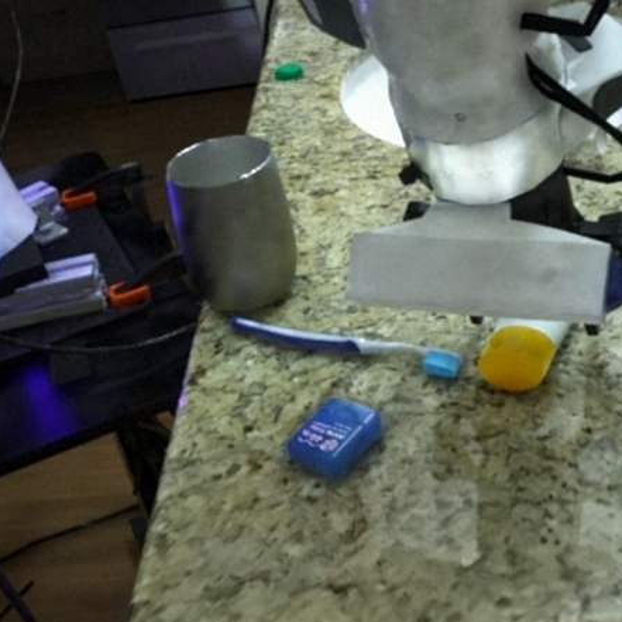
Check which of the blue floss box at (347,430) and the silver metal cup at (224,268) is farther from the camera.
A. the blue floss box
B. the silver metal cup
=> B
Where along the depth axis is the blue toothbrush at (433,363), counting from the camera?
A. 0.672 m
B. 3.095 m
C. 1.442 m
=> A
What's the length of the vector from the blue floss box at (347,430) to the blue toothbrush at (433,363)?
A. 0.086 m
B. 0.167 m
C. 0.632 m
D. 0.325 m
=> A
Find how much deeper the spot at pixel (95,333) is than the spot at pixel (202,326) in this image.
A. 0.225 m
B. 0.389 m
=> A
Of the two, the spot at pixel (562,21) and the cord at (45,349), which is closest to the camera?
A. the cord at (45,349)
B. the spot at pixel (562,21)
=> B
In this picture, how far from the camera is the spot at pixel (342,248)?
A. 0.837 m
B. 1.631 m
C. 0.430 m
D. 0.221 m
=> A
